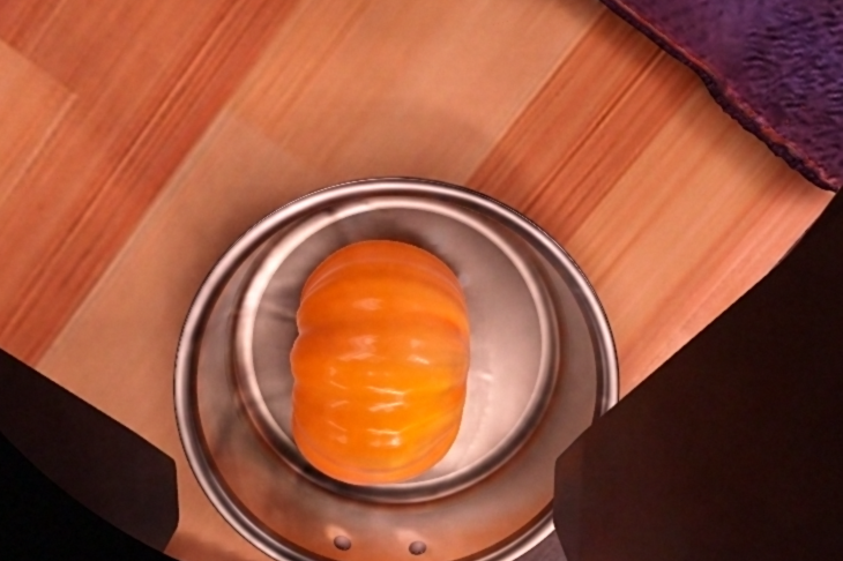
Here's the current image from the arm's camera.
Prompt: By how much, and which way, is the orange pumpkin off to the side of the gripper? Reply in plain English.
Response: With respect to the gripper tips, the lateral displacement of the orange pumpkin is 5 mm to the right.

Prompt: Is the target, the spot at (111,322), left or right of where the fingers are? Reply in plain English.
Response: The spot at (111,322) is positioned to the gripper's left.

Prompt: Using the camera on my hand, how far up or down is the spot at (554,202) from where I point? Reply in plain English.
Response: The up/down offset of the spot at (554,202) from the tool axis, in the end effector's frame, is 40 mm up.

